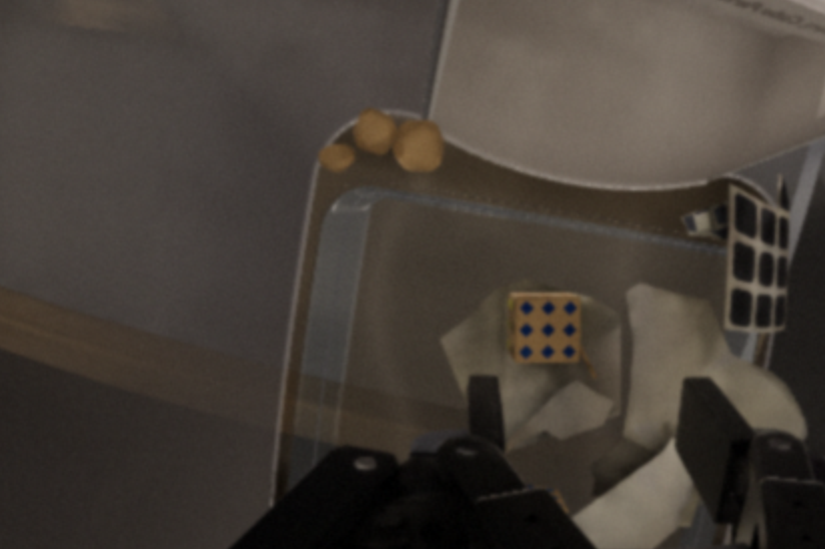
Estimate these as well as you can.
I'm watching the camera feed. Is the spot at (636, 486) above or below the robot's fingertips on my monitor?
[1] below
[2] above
1
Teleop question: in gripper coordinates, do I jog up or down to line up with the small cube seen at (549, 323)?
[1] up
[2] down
2
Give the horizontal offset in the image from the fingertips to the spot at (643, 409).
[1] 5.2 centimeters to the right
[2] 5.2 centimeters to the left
1
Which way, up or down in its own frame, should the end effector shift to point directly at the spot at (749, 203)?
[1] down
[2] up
2
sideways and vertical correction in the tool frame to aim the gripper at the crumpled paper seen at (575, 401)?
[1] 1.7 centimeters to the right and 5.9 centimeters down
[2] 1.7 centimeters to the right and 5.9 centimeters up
1
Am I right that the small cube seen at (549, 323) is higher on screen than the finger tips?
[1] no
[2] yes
2
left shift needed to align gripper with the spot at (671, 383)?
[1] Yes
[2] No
2
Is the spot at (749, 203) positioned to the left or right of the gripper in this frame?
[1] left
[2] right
2
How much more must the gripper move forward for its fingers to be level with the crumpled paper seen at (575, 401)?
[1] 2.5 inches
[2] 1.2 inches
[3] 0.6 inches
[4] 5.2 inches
4
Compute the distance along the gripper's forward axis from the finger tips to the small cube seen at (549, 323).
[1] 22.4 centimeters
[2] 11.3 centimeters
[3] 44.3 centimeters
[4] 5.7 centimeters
2
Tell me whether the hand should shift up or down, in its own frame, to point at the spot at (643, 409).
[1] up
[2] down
2
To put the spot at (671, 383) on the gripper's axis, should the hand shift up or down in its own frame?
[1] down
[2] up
1
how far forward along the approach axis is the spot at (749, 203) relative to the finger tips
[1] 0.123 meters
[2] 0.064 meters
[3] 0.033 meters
1
